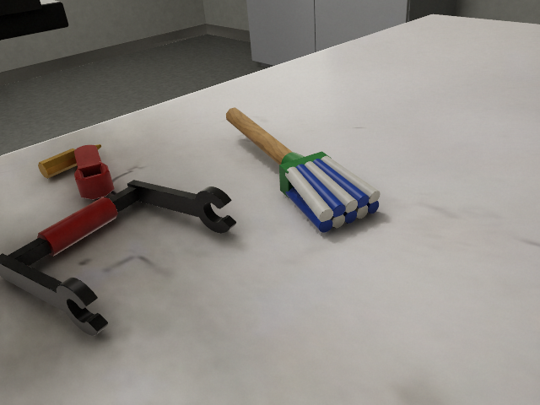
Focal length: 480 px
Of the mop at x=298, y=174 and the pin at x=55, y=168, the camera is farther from the pin.
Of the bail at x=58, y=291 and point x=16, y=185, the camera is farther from point x=16, y=185.
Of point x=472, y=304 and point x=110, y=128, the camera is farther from point x=110, y=128.
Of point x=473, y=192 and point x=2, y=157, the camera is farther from point x=2, y=157.
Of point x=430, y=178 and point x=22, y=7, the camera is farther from point x=22, y=7.
